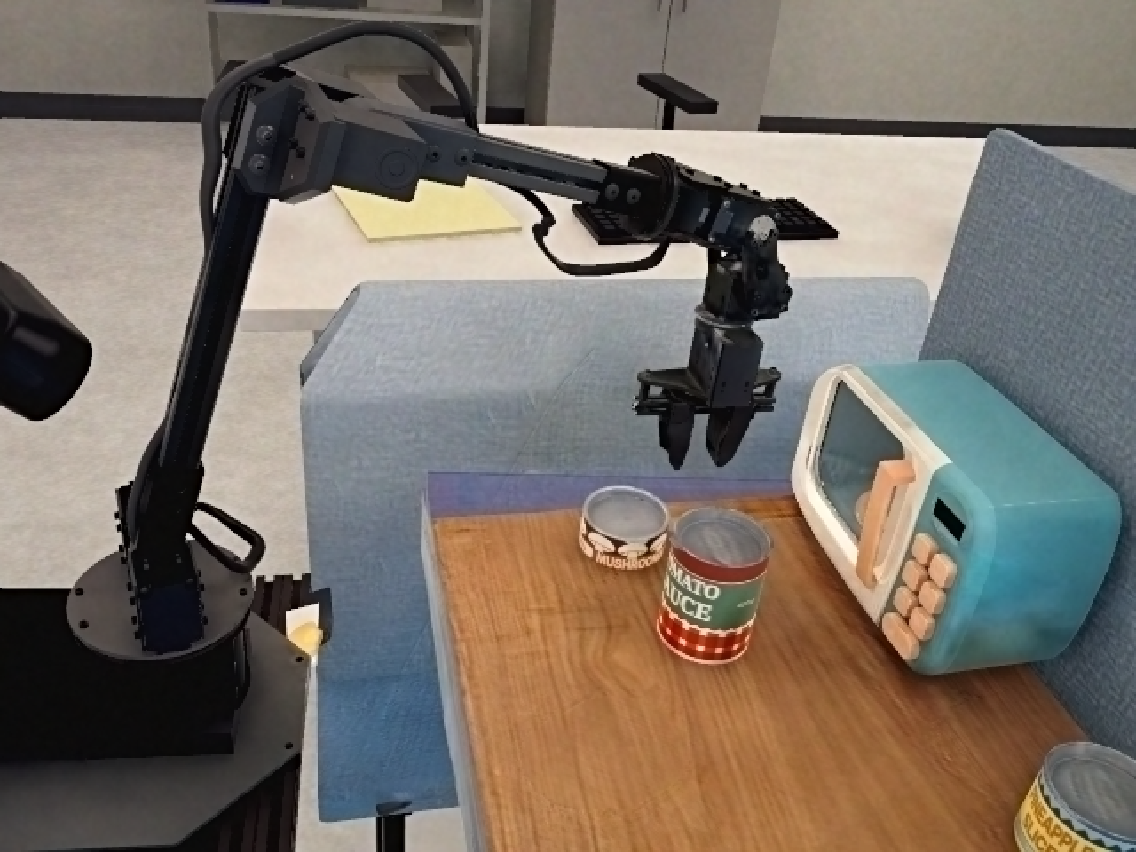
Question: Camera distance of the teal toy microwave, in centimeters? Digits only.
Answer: 59.0

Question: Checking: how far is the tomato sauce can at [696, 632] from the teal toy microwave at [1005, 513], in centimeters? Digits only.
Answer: 20.4

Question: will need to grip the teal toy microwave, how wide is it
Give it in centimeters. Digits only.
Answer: 17.3

